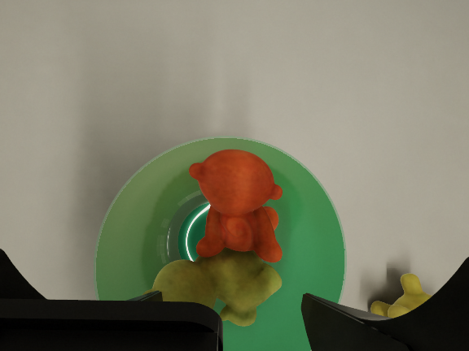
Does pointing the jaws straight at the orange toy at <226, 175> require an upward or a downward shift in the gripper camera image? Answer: up
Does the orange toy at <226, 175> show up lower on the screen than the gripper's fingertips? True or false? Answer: false
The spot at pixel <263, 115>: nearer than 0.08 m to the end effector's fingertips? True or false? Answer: false
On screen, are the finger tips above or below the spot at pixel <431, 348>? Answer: above
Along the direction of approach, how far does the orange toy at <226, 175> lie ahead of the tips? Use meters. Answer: 0.054 m
